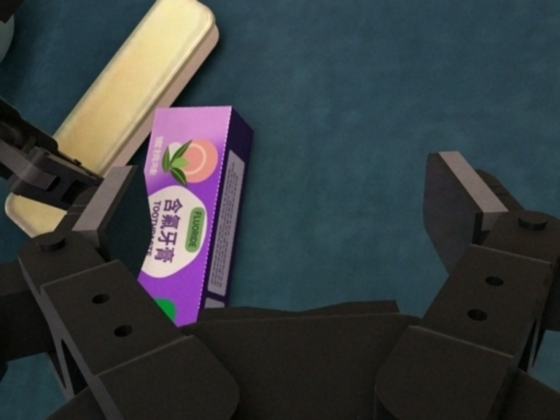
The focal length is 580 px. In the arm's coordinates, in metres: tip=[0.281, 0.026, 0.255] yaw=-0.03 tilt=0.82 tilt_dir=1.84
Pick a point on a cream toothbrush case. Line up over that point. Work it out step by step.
Cream toothbrush case: at (124, 160)
Going straight down, the gripper lands at: (391, 295)
Gap right in the image ≈ -0.173 m
Gap up in the image ≈ 0.109 m
Image right, in the arm's axes = (cos(yaw), sin(yaw)) = (cos(-0.03), sin(-0.03)) = (1.000, -0.030)
Image up, in the arm's axes = (-sin(yaw), cos(yaw)) = (0.030, 1.000)
Move = gap right × image right + gap up × image up = -0.173 × (1.000, -0.030) + 0.109 × (0.030, 1.000) = (-0.170, 0.114) m
New position = tip + move = (0.281, 0.026) + (-0.170, 0.114) = (0.111, 0.140) m
Length of the move = √((-0.170)² + 0.114²) = 0.205 m
Lined up before the move (within 0.02 m)? 0.205 ≥ 0.02, so no
